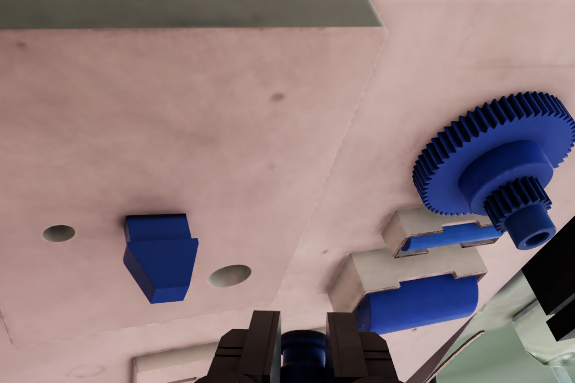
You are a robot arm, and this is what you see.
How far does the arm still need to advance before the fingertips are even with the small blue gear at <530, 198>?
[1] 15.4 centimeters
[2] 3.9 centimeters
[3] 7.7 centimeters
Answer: 3
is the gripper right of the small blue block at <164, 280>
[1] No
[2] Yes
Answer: 2
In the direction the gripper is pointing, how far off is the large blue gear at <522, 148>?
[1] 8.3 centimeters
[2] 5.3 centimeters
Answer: 1
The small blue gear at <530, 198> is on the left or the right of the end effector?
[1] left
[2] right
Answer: 2
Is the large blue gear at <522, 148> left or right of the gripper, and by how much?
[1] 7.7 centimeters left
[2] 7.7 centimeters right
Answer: 2
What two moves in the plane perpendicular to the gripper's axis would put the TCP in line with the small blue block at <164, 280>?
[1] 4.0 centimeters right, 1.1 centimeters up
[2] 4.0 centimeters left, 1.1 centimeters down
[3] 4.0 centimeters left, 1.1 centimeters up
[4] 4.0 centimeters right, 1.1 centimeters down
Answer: 3
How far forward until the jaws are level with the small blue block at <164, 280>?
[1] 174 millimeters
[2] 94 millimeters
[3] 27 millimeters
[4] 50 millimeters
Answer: 3
